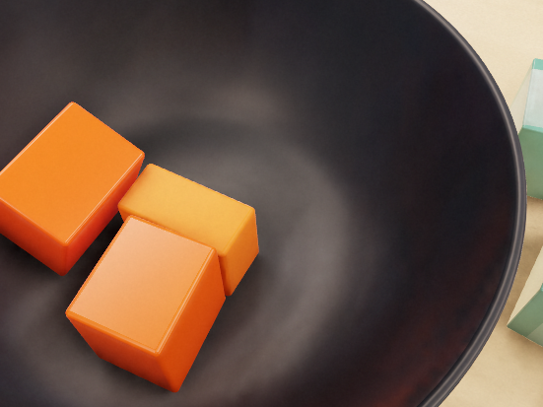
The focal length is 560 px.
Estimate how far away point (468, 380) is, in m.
0.160
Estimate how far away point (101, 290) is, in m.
0.141
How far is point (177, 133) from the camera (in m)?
0.211
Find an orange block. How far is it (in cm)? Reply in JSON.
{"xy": [66, 160], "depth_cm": 15.8}
